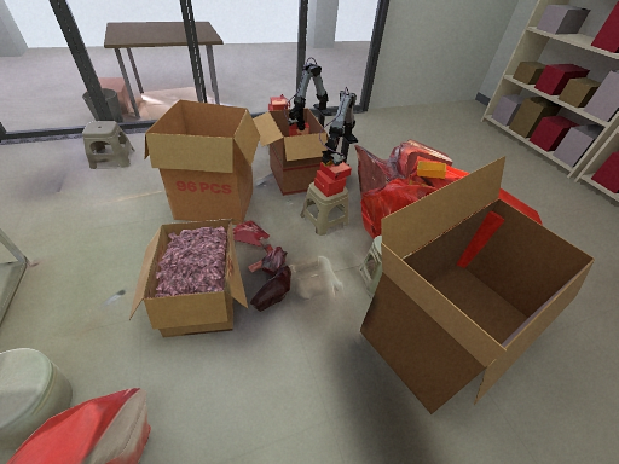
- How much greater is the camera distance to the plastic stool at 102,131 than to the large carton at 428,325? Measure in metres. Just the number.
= 1.28
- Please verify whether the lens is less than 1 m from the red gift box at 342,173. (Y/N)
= N
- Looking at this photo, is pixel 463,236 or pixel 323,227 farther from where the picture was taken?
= pixel 323,227
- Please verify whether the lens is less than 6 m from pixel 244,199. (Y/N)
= Y
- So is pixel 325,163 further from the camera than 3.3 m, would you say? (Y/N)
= N
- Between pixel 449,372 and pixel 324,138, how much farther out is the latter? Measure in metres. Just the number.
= 1.04
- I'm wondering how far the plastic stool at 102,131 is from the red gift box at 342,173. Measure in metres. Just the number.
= 2.01
